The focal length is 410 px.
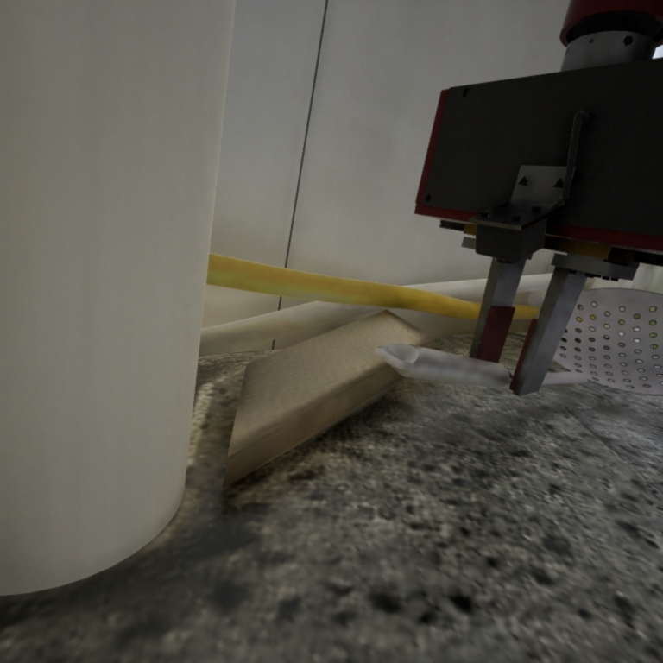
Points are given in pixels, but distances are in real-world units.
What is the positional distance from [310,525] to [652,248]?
17.3 cm

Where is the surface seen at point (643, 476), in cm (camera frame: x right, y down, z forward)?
(16.2, 7.5, 21.2)

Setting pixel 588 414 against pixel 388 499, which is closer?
pixel 388 499

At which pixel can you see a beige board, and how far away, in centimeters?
[318,374], 20.3 centimeters

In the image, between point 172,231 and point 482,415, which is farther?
point 482,415

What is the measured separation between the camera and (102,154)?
0.075 meters

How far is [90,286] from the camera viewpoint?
0.081 meters

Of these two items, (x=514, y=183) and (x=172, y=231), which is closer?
(x=172, y=231)

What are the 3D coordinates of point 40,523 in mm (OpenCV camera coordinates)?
(-66, 44, 93)

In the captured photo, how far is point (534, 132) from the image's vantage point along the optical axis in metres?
0.202

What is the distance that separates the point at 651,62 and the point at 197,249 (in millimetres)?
196

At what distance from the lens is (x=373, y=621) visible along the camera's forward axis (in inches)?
4.20

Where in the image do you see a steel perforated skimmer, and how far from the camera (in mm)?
(615, 299), 388 mm

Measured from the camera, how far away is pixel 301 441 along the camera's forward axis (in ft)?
0.572

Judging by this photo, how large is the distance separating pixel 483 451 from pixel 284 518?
0.376 feet

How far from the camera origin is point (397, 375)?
22.8 centimetres

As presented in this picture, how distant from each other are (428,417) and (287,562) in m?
0.131

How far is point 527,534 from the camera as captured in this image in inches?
5.93

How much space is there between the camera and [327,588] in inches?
4.47
